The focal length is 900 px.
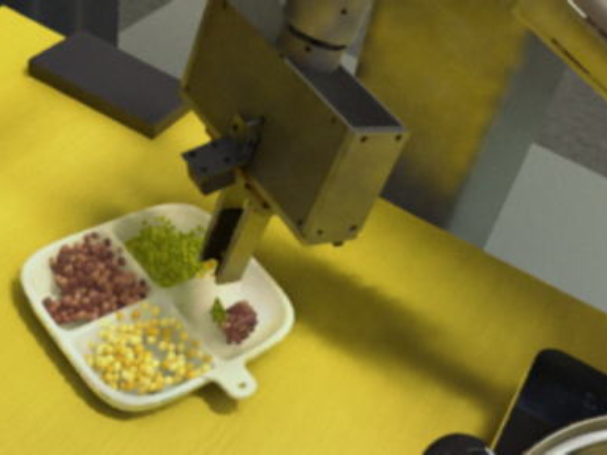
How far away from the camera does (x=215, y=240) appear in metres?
0.63

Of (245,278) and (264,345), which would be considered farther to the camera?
(245,278)

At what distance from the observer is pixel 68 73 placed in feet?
2.77

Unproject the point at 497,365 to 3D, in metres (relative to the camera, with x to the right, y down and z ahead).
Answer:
(0.154, 0.110, 0.707)

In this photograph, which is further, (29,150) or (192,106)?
(29,150)

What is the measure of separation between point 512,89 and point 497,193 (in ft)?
0.57

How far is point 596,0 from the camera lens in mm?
471

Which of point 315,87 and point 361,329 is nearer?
point 315,87

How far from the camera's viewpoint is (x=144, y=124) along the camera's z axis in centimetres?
81.7

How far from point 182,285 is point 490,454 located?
286mm

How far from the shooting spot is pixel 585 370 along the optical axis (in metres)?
0.65

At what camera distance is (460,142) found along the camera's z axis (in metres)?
0.80

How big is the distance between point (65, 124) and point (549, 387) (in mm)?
481

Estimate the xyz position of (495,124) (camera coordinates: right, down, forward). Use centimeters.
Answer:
(17.1, -9.2, 79.2)

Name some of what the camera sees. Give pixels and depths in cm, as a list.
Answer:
- dark rectangular block (119, 97): 83.3 cm
- white divided dish (226, 364): 63.0 cm

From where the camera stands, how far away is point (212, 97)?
591mm

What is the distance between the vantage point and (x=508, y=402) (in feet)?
2.24

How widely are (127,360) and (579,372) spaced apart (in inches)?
12.69
